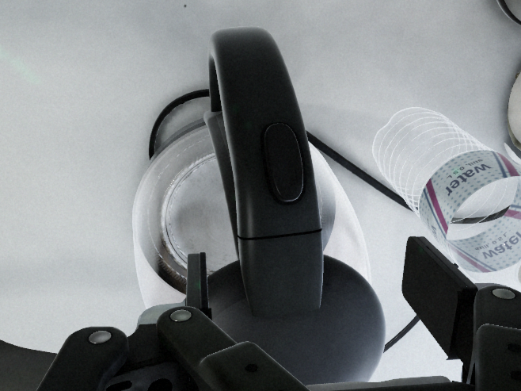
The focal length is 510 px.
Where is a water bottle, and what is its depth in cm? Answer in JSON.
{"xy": [496, 219], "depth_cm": 25.9}
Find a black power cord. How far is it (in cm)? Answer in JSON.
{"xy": [314, 140], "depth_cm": 38.9}
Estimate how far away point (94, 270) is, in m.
0.440
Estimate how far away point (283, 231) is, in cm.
21.4
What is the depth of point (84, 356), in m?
0.107
